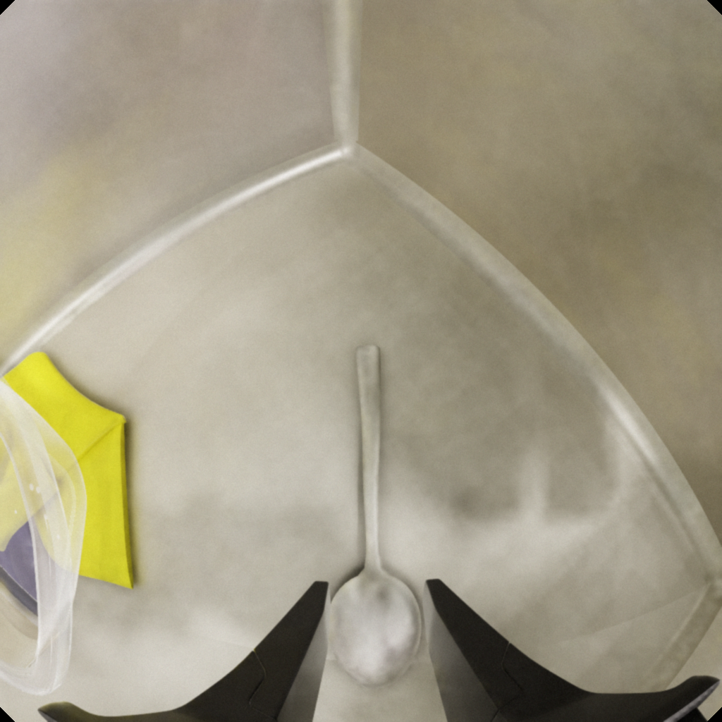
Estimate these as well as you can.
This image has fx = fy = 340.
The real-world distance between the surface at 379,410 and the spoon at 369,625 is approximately 4 inches.
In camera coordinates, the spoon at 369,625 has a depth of 4 inches.
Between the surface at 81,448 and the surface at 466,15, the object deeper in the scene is the surface at 81,448.
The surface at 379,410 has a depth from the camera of 6 inches.
